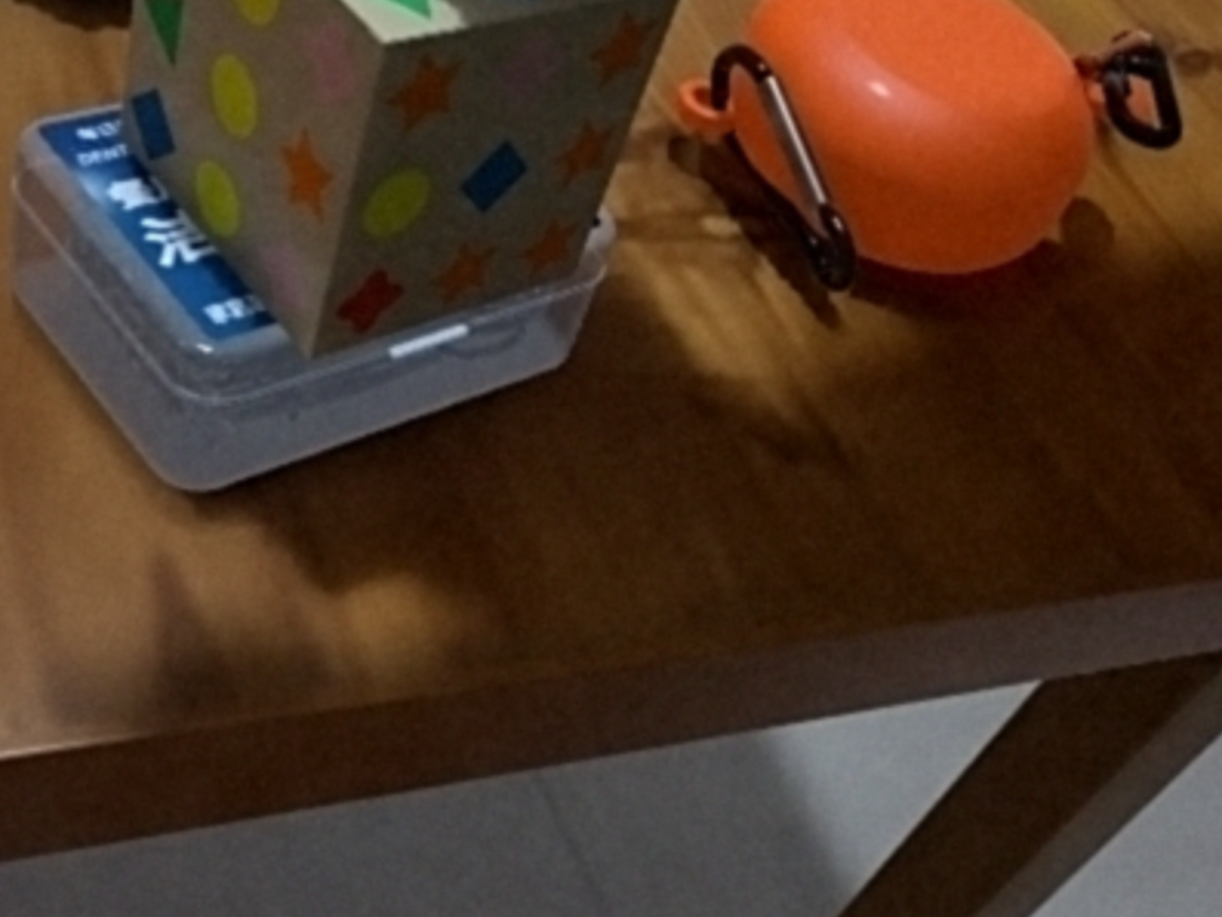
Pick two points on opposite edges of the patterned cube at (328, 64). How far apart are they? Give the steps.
Physical size ≈ 7.8 cm
Edge pixels: (129, 43), (641, 98)
Size in the image = √((641 - 129)² + (98 - 43)²) = 515 px
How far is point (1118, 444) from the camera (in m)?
0.354
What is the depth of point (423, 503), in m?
0.287
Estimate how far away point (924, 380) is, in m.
0.348
